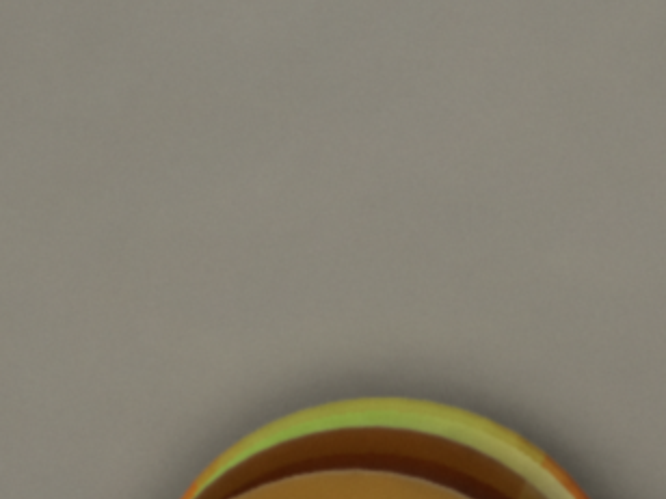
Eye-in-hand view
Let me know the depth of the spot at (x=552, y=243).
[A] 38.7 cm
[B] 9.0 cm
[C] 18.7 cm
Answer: C
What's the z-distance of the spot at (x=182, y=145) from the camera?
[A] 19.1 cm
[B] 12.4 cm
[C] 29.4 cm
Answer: A
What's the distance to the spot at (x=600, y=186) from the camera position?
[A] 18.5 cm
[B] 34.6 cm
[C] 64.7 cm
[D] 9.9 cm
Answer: A
